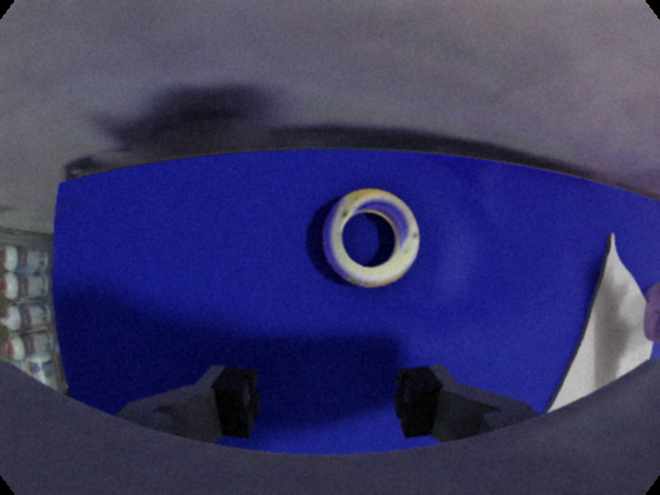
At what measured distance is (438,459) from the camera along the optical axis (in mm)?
29

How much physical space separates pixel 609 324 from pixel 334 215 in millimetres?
212

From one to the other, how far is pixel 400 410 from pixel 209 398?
0.06 meters

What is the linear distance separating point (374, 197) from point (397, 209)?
0.036ft

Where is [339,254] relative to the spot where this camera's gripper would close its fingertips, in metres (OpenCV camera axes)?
(0.005, -0.044, 0.029)

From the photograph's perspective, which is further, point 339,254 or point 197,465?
point 339,254

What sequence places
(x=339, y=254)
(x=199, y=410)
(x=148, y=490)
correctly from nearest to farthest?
(x=148, y=490), (x=199, y=410), (x=339, y=254)

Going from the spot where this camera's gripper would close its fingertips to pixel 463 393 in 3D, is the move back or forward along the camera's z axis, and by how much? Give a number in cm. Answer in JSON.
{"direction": "back", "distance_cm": 2.5}

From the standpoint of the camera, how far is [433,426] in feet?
0.21

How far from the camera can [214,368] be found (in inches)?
3.01

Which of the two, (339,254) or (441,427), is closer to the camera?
(441,427)

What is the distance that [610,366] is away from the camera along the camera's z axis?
0.391 feet

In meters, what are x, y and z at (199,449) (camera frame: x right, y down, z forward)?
(-0.020, 0.031, 0.031)

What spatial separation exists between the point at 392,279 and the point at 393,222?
0.03 meters

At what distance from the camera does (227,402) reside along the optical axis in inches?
2.55

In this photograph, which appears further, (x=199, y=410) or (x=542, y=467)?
(x=199, y=410)

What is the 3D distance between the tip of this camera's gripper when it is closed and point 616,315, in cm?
21.8

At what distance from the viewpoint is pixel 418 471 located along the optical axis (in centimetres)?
2.7

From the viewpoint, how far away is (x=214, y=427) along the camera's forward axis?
0.06 m

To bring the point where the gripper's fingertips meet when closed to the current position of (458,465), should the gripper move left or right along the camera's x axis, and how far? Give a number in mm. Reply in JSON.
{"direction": "right", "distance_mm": 19}

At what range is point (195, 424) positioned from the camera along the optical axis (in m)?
0.06

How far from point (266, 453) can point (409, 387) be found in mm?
48

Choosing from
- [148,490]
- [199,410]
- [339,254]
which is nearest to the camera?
[148,490]

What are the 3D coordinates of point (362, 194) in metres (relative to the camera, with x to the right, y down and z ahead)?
(0.014, -0.023, 0.115)

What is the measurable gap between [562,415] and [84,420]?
0.09 metres

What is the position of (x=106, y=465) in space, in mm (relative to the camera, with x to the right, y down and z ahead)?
(-32, 31, 21)

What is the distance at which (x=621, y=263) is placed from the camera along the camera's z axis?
0.403 ft
